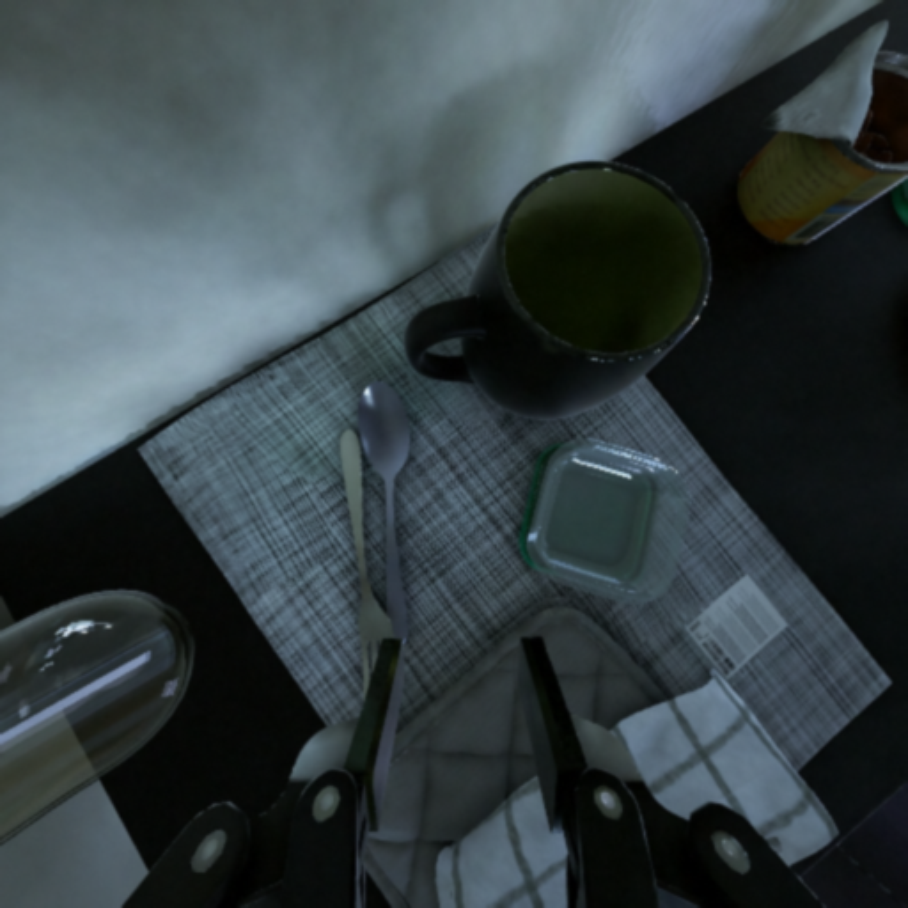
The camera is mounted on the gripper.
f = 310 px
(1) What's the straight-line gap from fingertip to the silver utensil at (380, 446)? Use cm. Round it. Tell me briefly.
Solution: 15 centimeters from the fingertips.
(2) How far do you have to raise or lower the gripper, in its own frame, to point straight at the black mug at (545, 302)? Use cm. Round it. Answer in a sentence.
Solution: That's 14 centimeters up, gripper frame.
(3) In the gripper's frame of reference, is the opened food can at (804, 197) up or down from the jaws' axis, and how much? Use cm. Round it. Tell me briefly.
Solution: Should be 22 centimeters up.
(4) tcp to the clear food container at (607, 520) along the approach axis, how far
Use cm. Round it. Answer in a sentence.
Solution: It's 11 centimeters.
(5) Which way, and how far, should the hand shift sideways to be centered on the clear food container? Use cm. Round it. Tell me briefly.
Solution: Roughly 11 centimeters right for the clear food container.
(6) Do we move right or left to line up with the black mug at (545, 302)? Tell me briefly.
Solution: Hmm, right.
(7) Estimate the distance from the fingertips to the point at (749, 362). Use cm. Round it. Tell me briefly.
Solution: About 30 centimeters straight-line.
